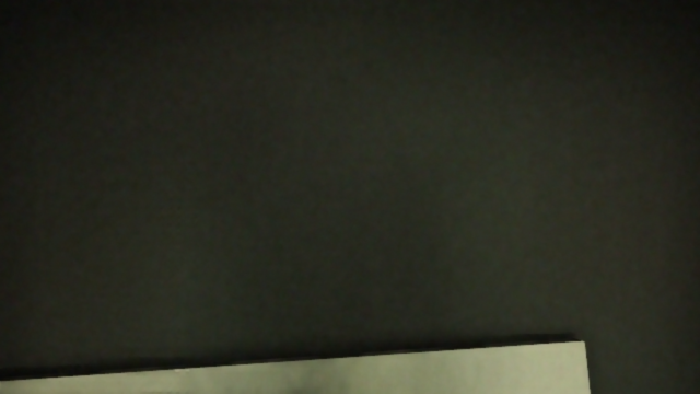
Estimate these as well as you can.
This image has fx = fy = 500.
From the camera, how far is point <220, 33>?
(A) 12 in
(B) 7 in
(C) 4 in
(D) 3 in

B

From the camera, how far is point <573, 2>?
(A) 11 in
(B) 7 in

B

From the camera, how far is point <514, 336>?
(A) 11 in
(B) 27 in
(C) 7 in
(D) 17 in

C

